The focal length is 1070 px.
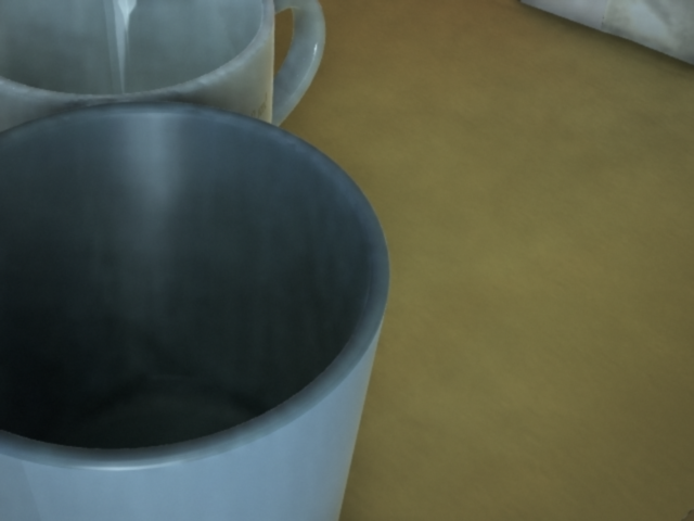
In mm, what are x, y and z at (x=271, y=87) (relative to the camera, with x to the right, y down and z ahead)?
(-19, -43, 263)

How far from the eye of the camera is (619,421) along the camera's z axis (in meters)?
0.277

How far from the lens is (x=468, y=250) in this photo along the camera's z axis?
12.59 inches

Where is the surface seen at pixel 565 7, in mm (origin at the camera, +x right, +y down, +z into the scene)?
(84, -98, 412)

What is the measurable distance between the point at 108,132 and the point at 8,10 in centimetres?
7.9

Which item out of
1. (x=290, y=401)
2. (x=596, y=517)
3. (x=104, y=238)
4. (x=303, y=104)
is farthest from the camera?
(x=303, y=104)

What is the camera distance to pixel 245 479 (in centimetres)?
16.7

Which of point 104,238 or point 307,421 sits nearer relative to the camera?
point 307,421

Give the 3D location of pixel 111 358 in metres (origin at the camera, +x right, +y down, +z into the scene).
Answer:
(-0.056, 0.023, 0.255)

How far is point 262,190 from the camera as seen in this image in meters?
0.220

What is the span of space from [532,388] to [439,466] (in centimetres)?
3.7

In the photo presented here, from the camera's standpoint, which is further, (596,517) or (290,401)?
(596,517)

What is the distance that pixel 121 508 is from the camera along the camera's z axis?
0.533 ft

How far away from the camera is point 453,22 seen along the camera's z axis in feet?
1.347

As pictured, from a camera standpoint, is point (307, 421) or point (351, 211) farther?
point (351, 211)

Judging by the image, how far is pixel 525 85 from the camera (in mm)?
383

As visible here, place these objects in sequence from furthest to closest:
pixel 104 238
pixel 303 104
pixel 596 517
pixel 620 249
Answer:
1. pixel 303 104
2. pixel 620 249
3. pixel 596 517
4. pixel 104 238

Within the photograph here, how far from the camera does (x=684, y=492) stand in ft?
0.862

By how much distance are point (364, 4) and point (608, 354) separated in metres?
0.186

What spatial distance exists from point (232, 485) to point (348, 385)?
0.024 m

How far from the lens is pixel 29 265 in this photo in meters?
0.223

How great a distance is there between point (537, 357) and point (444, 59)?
14.3cm

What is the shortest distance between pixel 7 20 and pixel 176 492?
160 mm
